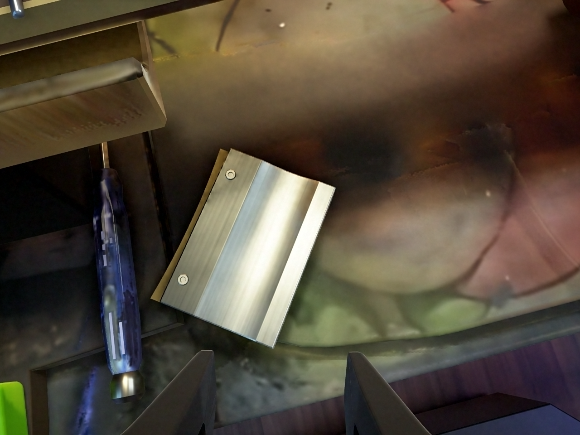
The silver metal block at (245, 292) is approximately 47 millimeters in width.
The Euclidean distance from the silver metal block at (245, 292) to the blue handled screwdriver at (110, 279) measures 49 millimeters.
The range from the camera to the silver metal block at (245, 292) is 178 millimeters.
